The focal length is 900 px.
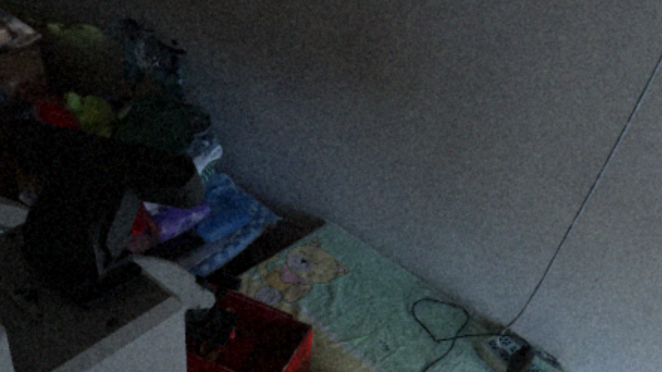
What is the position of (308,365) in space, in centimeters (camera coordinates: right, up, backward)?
(-4.6, -36.9, -184.2)

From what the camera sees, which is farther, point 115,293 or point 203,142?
point 203,142

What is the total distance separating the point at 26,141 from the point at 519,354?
128.4 cm

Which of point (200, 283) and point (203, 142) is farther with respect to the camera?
point (203, 142)

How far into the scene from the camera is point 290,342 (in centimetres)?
184.1

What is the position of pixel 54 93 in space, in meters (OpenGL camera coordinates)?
(-0.842, 0.282, -2.714)

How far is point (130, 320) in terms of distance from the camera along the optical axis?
0.726 m

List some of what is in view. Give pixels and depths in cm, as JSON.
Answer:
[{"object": "blue case", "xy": [209, 226], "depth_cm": 215.9}, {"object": "black charger", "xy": [528, 356], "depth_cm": 180.4}]

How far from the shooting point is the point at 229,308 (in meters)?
1.831

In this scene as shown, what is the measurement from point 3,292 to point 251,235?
4.757ft

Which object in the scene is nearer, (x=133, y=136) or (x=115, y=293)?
(x=115, y=293)

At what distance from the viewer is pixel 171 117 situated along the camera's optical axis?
2.198 m

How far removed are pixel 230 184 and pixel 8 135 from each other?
1.578 m

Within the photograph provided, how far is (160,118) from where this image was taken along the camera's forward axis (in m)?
2.190

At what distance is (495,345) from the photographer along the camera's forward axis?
6.245 ft

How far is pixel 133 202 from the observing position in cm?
75.4

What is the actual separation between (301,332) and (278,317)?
5.4 centimetres

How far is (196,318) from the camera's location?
1.610 meters
